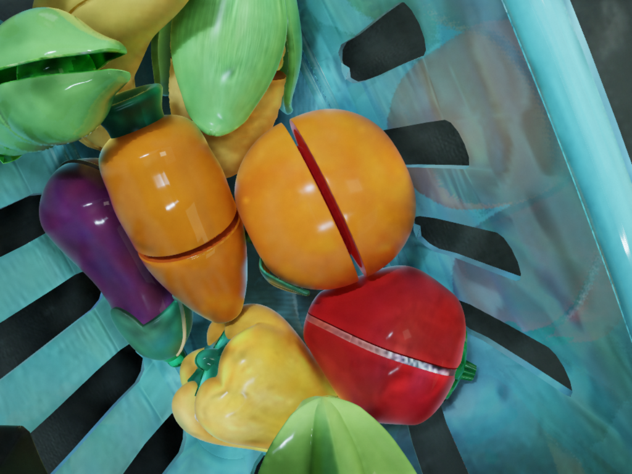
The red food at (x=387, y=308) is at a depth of 8.2 inches.
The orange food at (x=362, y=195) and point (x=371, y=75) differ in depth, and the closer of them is the orange food at (x=362, y=195).
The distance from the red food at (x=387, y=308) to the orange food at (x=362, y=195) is 1.5 inches.
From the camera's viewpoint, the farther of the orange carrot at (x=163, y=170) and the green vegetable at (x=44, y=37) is the orange carrot.
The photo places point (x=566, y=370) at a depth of 6.6 inches.
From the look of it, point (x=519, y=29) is 4.5 inches from the camera.
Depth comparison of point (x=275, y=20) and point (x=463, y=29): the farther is point (x=275, y=20).
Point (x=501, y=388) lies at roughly 8.7 inches from the camera.
